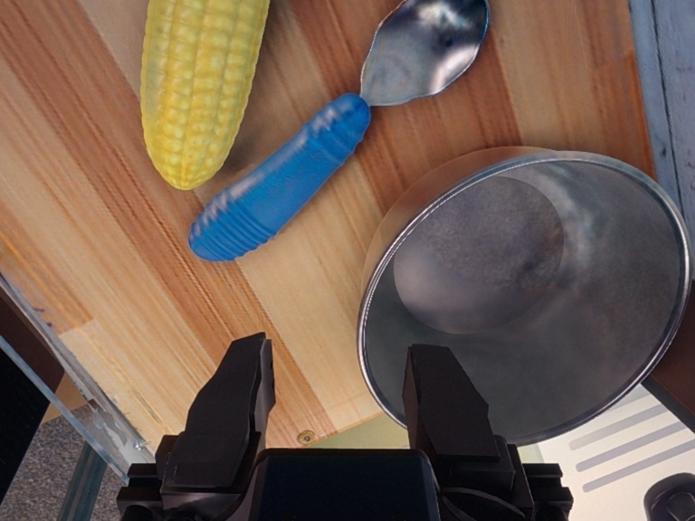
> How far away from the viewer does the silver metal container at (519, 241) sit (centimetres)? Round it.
Approx. 23 cm
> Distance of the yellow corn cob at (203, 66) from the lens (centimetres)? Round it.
Approx. 15 cm
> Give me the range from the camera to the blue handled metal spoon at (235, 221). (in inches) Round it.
Approx. 8 in
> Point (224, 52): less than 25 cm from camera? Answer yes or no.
Yes
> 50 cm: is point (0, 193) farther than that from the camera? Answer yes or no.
No
